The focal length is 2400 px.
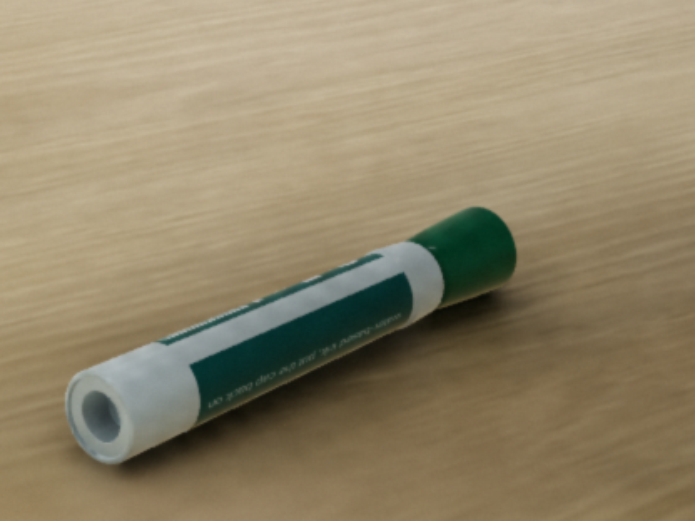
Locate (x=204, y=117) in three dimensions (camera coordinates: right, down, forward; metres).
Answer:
(-0.037, -0.037, 0.619)

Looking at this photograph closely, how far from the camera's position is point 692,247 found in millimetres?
553

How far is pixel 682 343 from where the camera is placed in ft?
1.656

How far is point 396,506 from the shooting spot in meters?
0.434

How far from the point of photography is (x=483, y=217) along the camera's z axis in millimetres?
515

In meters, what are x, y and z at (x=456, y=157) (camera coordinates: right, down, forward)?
(0.027, -0.026, 0.600)

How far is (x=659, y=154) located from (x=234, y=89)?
115mm

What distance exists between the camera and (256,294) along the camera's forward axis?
20.34 inches

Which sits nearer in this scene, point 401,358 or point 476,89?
point 401,358

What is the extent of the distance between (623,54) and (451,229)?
0.627 feet

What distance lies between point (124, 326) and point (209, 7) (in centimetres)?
22.7

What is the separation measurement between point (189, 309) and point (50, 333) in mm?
31

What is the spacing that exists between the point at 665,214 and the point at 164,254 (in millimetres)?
122

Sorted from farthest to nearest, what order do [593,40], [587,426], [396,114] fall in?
[593,40]
[396,114]
[587,426]

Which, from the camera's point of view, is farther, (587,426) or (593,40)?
(593,40)

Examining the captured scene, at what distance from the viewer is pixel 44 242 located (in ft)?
1.763

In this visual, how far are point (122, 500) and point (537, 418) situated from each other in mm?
87

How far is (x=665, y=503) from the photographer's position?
44.0cm

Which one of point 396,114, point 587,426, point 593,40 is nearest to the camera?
point 587,426

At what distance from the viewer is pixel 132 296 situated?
513 mm

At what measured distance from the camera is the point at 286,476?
1.450 ft

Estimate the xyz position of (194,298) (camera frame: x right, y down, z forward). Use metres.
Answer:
(-0.033, 0.008, 0.514)

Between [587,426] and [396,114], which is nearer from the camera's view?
[587,426]
